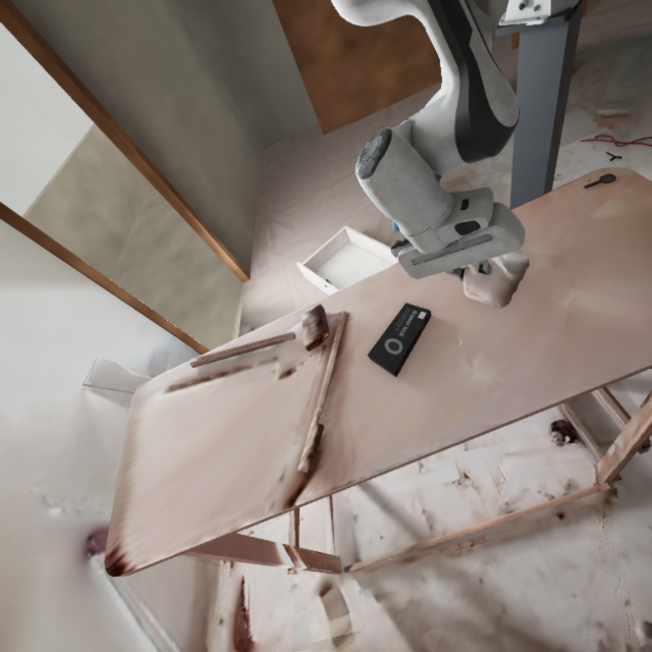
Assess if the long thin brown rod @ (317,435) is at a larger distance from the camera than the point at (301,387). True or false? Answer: false
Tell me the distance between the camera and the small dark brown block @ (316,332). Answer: 71.5 cm
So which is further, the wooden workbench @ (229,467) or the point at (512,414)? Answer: the wooden workbench @ (229,467)
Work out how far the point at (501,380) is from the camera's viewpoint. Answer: 54.3 cm
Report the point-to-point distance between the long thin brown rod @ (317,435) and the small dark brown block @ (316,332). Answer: 22.0 cm
